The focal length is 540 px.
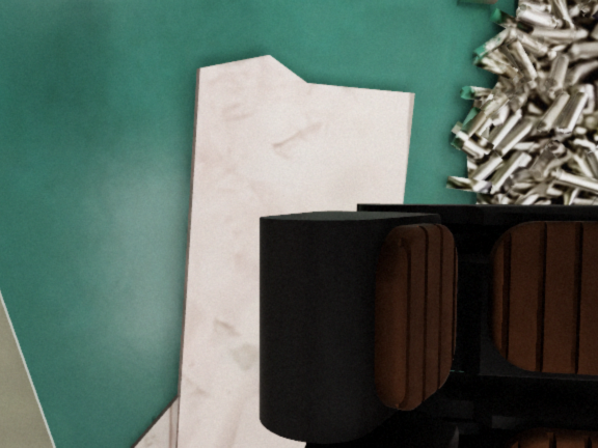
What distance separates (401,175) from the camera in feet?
0.69

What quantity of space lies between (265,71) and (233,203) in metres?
0.05

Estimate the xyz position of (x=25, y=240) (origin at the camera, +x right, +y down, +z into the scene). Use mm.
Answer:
(-84, 5, 161)

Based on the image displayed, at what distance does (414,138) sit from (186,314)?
111 millimetres

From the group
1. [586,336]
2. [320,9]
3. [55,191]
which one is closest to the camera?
[586,336]

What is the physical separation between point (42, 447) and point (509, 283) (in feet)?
3.43

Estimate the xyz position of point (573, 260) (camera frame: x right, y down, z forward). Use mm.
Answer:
(31, 4, 63)

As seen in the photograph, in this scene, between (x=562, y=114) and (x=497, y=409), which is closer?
(x=497, y=409)

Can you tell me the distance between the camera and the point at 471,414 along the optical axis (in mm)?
68

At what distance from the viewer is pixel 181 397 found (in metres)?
0.19

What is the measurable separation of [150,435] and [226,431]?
2.8 cm

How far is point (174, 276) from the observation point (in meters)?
0.18

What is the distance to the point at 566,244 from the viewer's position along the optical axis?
6.3 centimetres

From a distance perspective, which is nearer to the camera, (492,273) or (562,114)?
(492,273)

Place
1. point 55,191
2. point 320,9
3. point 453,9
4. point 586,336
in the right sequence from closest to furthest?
point 586,336, point 55,191, point 320,9, point 453,9

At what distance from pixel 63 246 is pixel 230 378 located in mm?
76

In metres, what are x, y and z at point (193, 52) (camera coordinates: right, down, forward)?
(-0.034, -0.055, 0.171)

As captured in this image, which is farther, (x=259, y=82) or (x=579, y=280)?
(x=259, y=82)

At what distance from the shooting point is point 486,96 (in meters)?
0.22

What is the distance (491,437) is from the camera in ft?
0.24

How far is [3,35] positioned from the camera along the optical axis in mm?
148

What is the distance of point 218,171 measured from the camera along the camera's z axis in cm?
17.9

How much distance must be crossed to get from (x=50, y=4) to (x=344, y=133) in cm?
10.3
